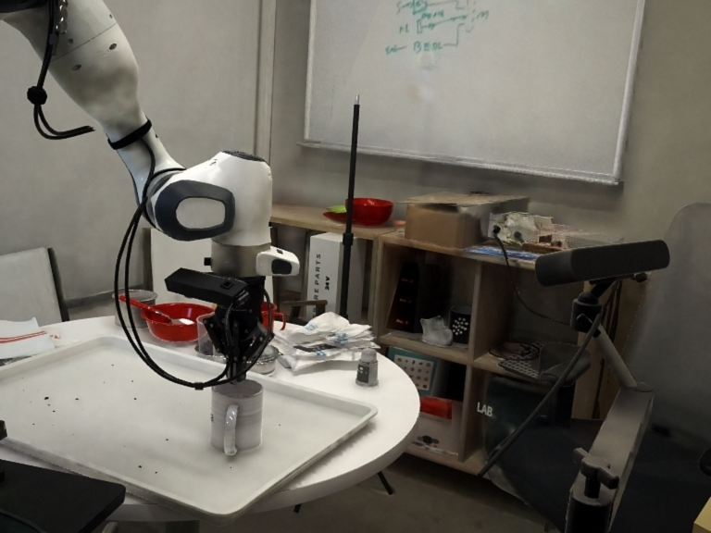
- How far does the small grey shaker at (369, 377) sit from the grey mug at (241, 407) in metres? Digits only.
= 0.40
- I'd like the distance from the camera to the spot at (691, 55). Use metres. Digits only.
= 2.45
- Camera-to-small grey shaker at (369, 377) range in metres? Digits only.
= 1.65
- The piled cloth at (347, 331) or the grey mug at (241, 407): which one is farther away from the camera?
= piled cloth
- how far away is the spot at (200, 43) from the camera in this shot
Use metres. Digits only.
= 2.88
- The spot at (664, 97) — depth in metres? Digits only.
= 2.51
